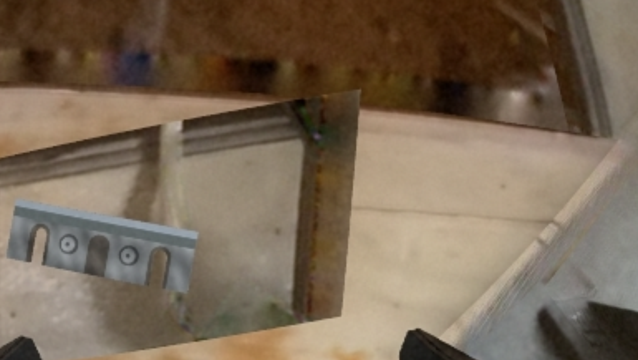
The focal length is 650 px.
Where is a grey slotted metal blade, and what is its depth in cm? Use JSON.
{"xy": [83, 241], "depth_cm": 28.5}
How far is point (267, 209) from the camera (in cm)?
29.1
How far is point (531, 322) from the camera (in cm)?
28.8
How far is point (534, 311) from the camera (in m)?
0.29
